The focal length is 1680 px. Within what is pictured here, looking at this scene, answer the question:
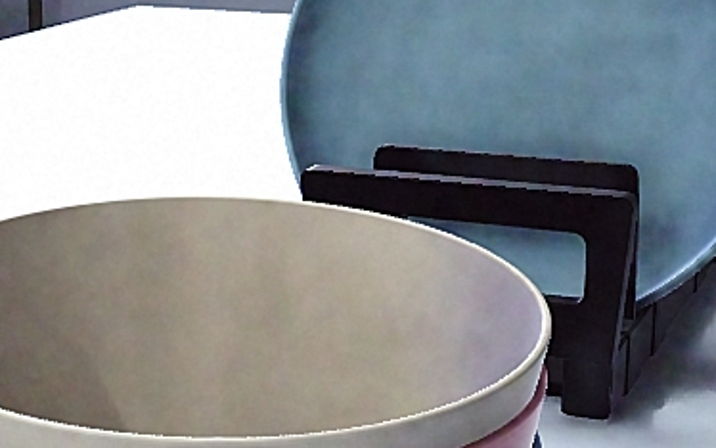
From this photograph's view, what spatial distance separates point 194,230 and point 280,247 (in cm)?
2.2

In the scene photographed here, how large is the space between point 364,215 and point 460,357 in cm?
4.4

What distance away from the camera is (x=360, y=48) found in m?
0.68

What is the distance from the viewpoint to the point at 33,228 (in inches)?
15.64

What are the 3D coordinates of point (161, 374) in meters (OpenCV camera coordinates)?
(-0.049, 0.038, 0.417)

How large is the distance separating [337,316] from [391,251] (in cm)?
2.3

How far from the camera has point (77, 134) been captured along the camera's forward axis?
1.04 meters

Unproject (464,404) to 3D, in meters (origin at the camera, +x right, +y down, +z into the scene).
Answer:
(0.019, 0.033, 0.304)

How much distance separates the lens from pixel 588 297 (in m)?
0.56

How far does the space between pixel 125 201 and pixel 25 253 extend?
2.9cm

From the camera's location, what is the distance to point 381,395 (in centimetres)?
40.7

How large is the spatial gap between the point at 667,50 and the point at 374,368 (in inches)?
10.73

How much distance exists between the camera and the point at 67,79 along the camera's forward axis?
1.24 m

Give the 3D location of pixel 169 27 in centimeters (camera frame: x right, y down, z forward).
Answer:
(-17.1, -17.8, 151.9)

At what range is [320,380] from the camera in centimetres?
41.5

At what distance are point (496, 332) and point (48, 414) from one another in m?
0.11

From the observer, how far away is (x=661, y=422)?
1.876 ft

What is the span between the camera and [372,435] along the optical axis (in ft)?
0.96
